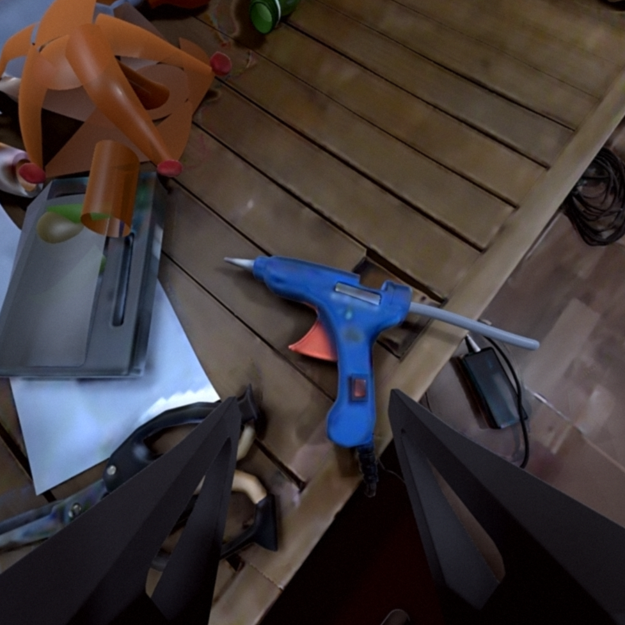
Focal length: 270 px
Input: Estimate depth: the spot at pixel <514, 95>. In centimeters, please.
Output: Roughly 25.3 centimetres.
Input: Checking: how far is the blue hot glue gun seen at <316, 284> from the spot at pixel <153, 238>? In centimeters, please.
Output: I get 12.5 centimetres.
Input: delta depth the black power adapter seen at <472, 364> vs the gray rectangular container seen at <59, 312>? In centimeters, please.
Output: That's about 33.9 centimetres.
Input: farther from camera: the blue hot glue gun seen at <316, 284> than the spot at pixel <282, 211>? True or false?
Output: false
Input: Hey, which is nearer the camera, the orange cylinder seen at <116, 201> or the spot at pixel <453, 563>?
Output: The nearer one is the spot at pixel <453, 563>.
